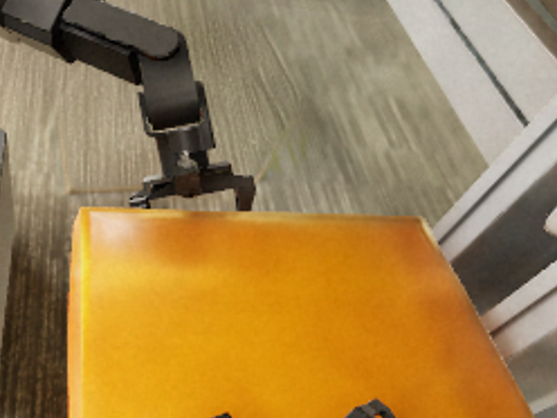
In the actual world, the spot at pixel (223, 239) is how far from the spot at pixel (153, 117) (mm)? About 160 mm.
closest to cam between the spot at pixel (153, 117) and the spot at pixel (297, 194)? The spot at pixel (153, 117).
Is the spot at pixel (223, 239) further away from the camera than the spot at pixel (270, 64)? No.
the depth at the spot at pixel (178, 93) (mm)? About 581 mm.
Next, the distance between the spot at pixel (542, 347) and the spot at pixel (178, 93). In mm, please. About 455 mm.
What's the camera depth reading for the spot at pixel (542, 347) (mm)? About 614 mm.
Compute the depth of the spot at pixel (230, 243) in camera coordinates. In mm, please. About 545 mm.
